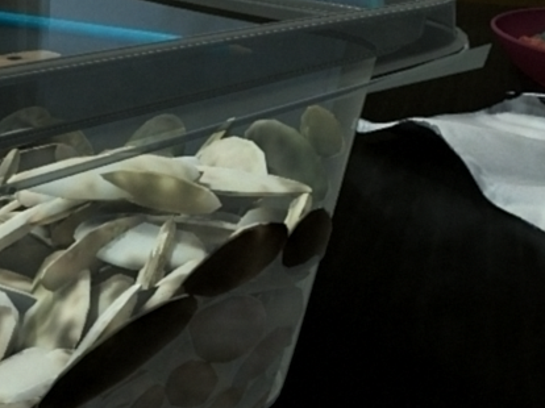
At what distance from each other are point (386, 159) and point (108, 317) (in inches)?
6.57

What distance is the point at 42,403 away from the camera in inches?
3.03

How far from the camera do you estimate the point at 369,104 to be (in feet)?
0.972

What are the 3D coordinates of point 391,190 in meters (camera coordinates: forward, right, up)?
(0.215, 0.034, 0.004)

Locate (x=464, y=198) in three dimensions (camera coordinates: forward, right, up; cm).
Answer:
(21.1, 5.4, 0.2)

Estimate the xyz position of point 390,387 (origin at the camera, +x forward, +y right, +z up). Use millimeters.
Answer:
(133, 21, -32)

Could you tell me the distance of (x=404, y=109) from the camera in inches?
11.46

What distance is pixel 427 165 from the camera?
0.235m

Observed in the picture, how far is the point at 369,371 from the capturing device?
0.137 metres

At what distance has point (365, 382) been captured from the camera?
0.134m

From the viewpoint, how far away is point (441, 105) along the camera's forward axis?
0.298 m

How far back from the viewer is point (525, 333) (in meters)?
0.148

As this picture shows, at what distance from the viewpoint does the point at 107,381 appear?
8.5 centimetres

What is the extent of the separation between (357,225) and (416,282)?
0.030 meters

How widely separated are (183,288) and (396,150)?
0.166 meters
